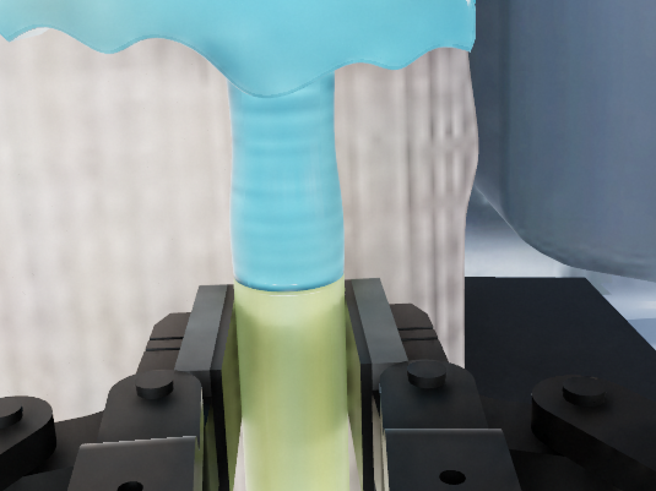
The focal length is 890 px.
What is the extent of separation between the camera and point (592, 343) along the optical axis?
0.471 m

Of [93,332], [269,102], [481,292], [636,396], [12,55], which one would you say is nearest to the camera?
[636,396]

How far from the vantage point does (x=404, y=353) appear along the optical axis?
0.125 metres

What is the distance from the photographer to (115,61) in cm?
18.7

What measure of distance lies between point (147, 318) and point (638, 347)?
13.09 inches

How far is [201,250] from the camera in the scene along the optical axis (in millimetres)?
201

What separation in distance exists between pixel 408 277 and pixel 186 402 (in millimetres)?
103

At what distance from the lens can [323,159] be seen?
137mm

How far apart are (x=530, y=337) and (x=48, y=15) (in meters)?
0.390

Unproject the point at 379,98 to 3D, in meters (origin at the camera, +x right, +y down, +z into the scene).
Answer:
(0.011, -0.032, 0.193)

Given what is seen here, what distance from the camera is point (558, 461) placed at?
10.7cm

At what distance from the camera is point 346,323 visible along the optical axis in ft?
0.482

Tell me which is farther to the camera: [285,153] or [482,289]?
[482,289]

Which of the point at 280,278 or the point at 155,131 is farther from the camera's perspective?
the point at 155,131

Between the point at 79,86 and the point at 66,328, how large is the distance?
57 millimetres

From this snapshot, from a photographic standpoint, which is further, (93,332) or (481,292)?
(481,292)

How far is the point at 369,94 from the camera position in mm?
192

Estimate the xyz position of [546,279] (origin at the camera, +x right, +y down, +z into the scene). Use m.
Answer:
(0.135, 0.021, 0.562)

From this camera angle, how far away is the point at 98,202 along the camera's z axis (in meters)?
0.196

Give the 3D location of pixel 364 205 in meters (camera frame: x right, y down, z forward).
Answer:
(0.008, -0.009, 0.200)

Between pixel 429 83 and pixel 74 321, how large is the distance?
98mm

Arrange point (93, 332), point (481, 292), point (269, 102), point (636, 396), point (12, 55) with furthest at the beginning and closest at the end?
point (481, 292)
point (93, 332)
point (12, 55)
point (269, 102)
point (636, 396)
